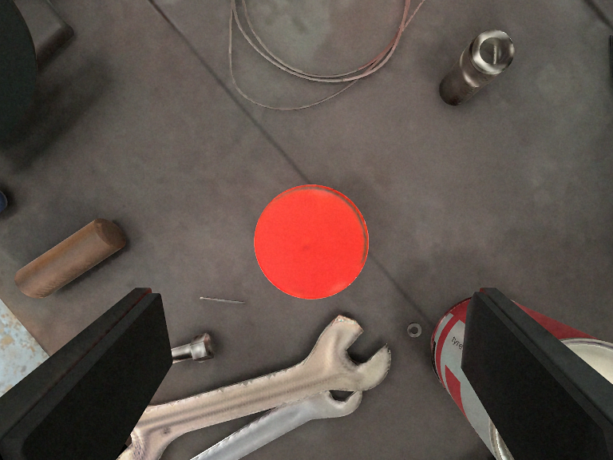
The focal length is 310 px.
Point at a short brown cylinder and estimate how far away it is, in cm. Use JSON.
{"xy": [45, 279], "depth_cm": 18.4}
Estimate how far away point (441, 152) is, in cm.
19.7
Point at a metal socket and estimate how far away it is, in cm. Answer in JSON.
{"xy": [469, 71], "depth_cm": 15.7}
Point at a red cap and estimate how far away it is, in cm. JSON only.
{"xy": [303, 224], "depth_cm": 14.9}
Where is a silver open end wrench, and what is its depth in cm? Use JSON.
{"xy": [278, 415], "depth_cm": 20.1}
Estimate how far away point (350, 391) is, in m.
0.204
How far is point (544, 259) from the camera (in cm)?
19.8
